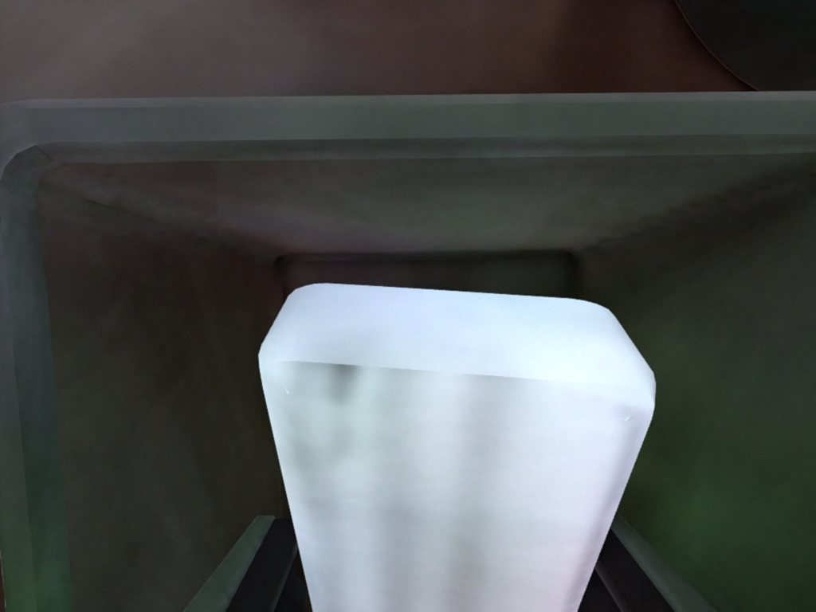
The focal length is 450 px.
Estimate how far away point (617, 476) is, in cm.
7.6
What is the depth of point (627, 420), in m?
0.07
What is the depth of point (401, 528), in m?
0.09
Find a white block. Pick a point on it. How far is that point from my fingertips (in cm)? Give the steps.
Where the fingertips would meet: pixel (436, 538), depth: about 12.1 cm
White block: pixel (435, 501), depth: about 8.3 cm
Forward = object depth - fingertip depth = 8.3 - 12.1 = -3.8 cm
Right of the fingertips: about -0.2 cm
Down from the fingertips: about -2.6 cm
Straight-line distance = sqrt(forward^2 + right^2 + down^2) = sqrt((-3.8)^2 + (-0.2)^2 + (-2.6)^2) = 4.6 cm
